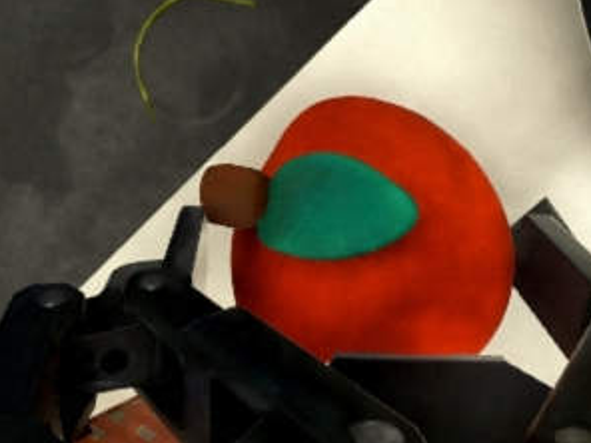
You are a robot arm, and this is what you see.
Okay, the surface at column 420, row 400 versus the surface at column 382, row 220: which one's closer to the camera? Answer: the surface at column 420, row 400
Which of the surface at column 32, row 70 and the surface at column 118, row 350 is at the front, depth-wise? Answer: the surface at column 118, row 350
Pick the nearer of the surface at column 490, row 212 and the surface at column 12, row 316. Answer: the surface at column 12, row 316
